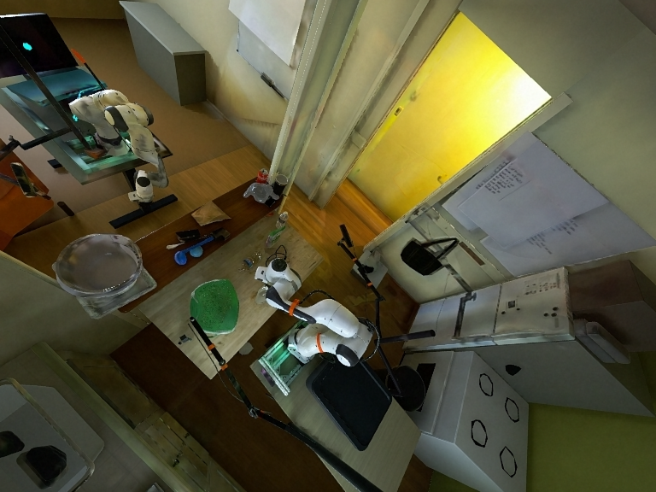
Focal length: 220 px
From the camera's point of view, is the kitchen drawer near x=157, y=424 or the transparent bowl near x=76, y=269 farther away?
the kitchen drawer

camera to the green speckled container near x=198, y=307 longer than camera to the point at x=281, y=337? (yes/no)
no

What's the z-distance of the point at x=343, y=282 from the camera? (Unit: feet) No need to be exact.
9 ft

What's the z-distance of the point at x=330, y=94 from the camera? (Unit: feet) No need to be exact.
7 ft

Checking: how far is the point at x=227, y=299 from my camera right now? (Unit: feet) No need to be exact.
4 ft

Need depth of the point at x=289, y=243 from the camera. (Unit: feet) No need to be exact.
6 ft

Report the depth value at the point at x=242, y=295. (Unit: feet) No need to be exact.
5 ft

